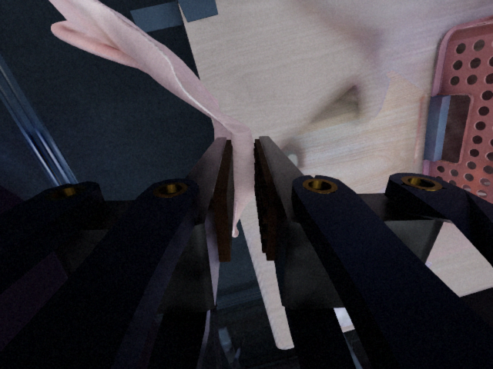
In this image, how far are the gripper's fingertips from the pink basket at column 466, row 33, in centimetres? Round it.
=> 28 cm.
